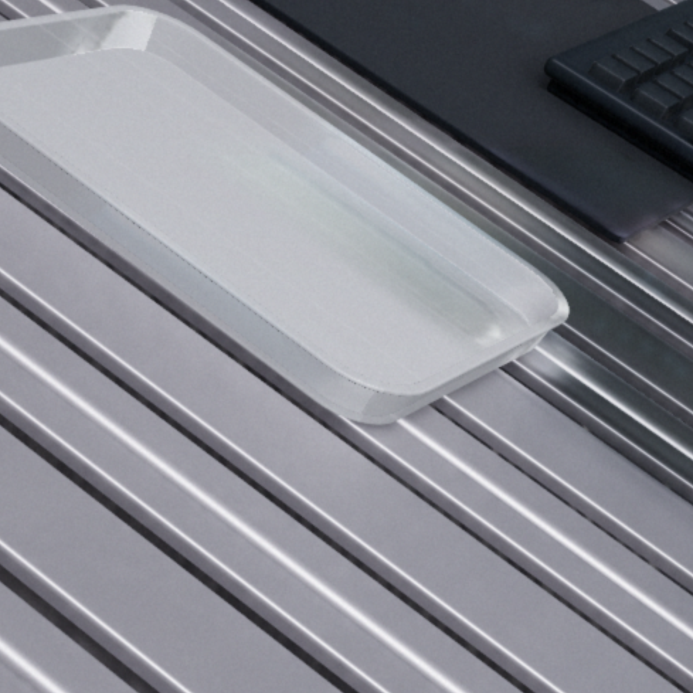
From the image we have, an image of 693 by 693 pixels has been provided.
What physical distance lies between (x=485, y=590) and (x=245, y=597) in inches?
2.53

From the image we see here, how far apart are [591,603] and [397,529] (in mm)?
51

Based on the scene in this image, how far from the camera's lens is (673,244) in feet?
2.336

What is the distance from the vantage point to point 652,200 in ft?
2.389

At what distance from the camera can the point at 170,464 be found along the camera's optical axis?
1.558 ft

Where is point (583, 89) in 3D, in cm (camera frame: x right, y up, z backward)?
(8.6, 9.3, -76.3)

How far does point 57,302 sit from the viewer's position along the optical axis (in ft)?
1.680

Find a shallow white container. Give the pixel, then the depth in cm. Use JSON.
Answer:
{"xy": [369, 244], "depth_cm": 60.6}

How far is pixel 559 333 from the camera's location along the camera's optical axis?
2.052ft

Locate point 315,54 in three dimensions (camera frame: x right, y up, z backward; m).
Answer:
(-0.011, 0.099, -0.717)

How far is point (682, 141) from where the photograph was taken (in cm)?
75.3

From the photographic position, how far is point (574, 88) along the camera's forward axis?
2.509 ft

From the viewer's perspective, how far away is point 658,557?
535 mm
